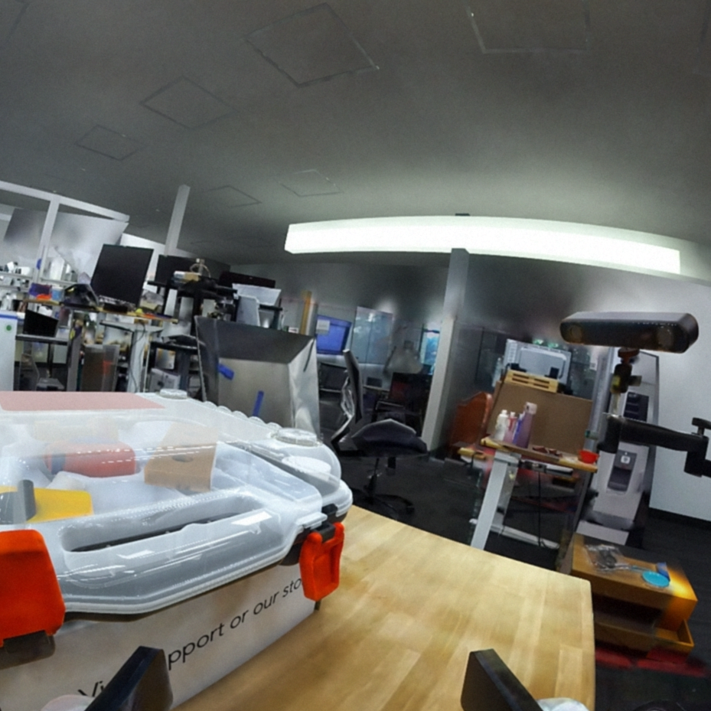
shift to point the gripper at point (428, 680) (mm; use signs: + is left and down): -92, +149
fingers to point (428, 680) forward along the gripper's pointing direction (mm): 165
